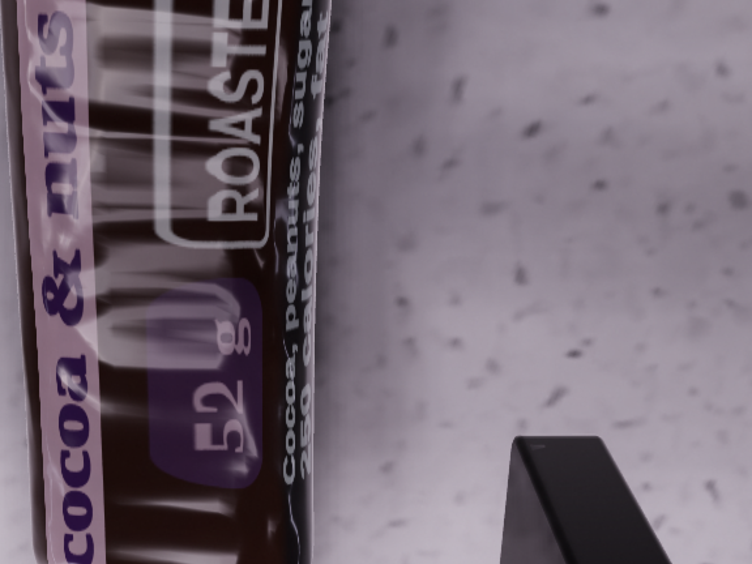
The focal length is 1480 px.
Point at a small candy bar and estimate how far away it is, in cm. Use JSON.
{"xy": [150, 520], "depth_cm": 18.4}
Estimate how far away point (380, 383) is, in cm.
19.9
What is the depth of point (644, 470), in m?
0.205
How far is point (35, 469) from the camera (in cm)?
18.3
